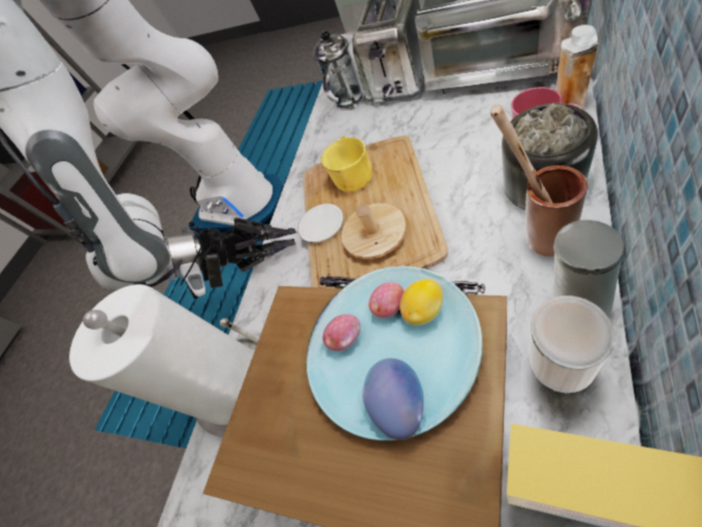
### the depth at pixel <513, 49> (cm)? Use a full sentence.
From the lens, pixel <513, 49> is about 89 centimeters away.

### the depth at the pink speckled fruit near <341, 329> (cm)? Use a full sentence.
From the lens, the pink speckled fruit near <341, 329> is about 56 centimeters away.

### the depth at pixel <517, 243> (cm)? Use a full sentence.
From the lens, pixel <517, 243> is about 74 centimeters away.

### the depth at the yellow cereal box near <624, 483> (cm)? Use a full sentence.
From the lens, the yellow cereal box near <624, 483> is about 27 centimeters away.

### the depth at the light wooden utensil near <498, 116> (cm)? Use a full sentence.
From the lens, the light wooden utensil near <498, 116> is about 52 centimeters away.

